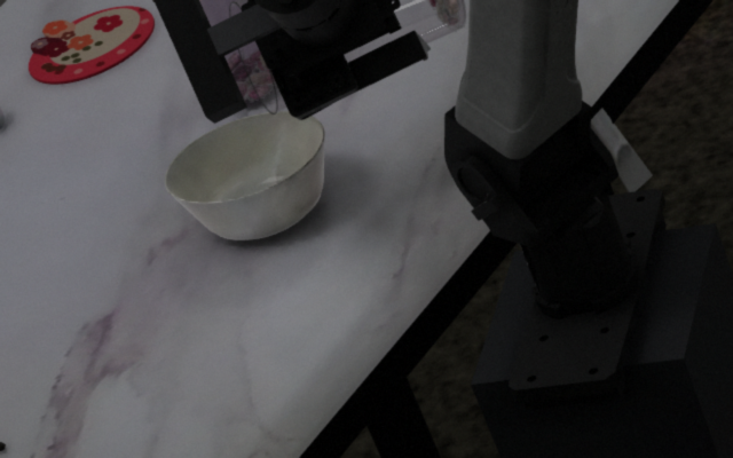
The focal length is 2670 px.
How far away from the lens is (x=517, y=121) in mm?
1592

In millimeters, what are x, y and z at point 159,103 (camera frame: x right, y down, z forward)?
(-166, -101, 2141)

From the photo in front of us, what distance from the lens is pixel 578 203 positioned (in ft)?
5.424

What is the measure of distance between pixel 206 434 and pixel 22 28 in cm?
72.0

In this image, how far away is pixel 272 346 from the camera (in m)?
1.793

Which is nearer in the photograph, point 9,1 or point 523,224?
point 523,224

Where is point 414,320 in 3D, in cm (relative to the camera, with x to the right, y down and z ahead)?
(3.1, 6.0, 176.0)

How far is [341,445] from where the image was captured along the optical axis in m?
1.710

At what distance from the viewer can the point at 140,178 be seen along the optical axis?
2050 millimetres

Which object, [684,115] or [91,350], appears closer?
[91,350]

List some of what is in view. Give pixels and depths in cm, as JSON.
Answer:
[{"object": "red patterned coaster", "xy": [86, 46], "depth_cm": 226.8}, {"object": "small white bowl", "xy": [273, 152], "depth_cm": 196.4}]

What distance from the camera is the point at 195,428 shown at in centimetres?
174.4

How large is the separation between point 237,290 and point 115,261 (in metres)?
0.133

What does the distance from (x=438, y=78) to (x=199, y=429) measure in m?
0.404

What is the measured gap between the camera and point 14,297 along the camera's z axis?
6.452 ft

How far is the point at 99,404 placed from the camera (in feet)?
5.929

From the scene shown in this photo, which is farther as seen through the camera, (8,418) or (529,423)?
(8,418)

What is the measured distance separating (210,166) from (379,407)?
303 mm
